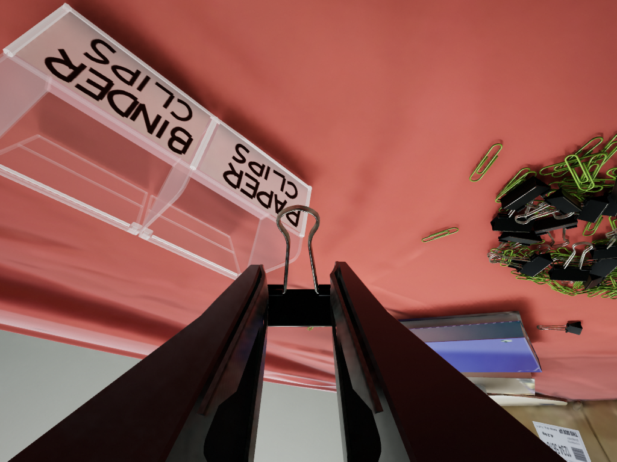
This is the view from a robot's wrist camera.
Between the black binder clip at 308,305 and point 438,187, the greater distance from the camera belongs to point 438,187.
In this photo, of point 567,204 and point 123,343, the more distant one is point 123,343.
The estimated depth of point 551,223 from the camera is 219 mm.
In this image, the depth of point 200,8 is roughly 139 mm.
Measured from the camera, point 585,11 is 123 mm away.
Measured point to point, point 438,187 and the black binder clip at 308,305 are 153 mm apart.
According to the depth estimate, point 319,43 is 144 mm from the camera.
